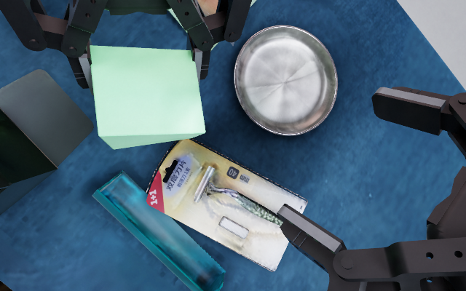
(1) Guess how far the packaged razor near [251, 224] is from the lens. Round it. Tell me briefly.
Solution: Looks like 37 cm.
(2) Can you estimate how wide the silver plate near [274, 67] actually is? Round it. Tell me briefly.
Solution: I'd say 14 cm.
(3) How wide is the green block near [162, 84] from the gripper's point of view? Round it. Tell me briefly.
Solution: About 7 cm across.
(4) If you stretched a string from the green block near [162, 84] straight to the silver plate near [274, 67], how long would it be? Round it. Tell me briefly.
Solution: My estimate is 22 cm.
